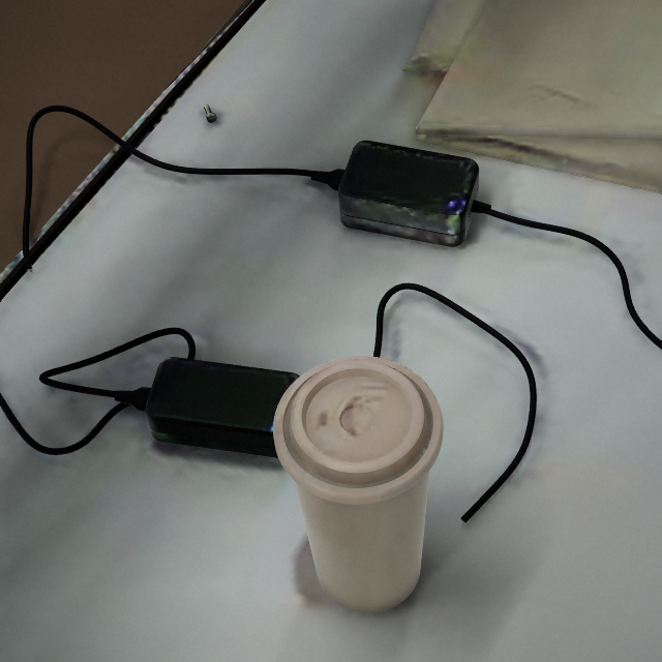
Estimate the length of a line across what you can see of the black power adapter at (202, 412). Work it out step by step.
Real span ≈ 5.2 cm
Edge pixels: (198, 446), (210, 362)
Span in the image = √((210 − 198)² + (446 − 362)²) = 85 px
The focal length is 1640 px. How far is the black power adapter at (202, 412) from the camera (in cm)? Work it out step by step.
Distance = focal length × real span / span in the image = 1640 × 5.2 / 85 = 100.3 cm
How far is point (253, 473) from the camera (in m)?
0.987
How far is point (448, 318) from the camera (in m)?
1.048
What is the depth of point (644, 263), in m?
1.065
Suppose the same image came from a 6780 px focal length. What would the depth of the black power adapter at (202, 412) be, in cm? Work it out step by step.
Distance = focal length × real span / span in the image = 6780 × 5.2 / 85 = 414.8 cm
